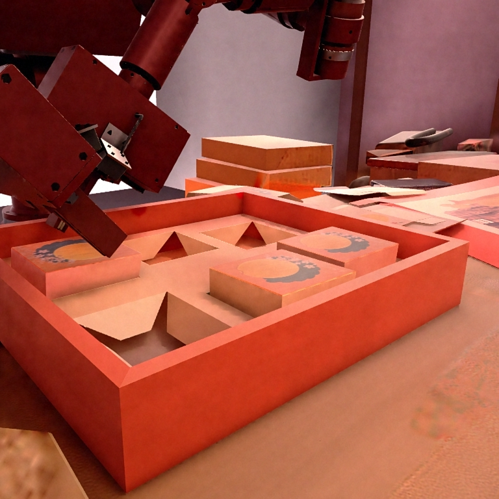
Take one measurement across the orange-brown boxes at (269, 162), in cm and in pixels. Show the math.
Physical size ≈ 52.5 cm
Opposite edges: (201, 154), (331, 171)
Apparent size = √((331 - 201)² + (171 - 154)²) = 131 px
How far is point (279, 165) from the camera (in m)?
1.731
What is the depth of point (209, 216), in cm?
64.7
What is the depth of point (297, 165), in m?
1.779
